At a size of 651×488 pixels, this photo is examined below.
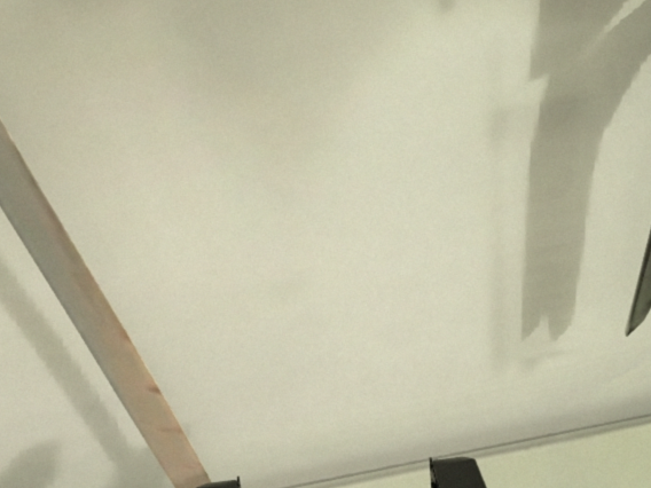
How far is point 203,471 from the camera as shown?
270mm

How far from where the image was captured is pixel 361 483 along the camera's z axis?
0.390 m

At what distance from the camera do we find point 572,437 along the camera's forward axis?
15.67 inches

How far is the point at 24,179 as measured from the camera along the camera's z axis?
15.6cm

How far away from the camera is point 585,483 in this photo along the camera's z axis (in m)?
0.386

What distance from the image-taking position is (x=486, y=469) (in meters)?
0.391

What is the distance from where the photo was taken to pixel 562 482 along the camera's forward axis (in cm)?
38.7

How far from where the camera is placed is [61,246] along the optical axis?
175 mm
